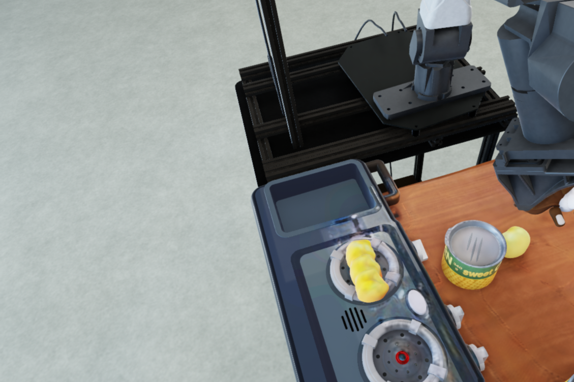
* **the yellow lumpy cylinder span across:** 1.4 inches
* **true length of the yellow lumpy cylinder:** 3.0 inches
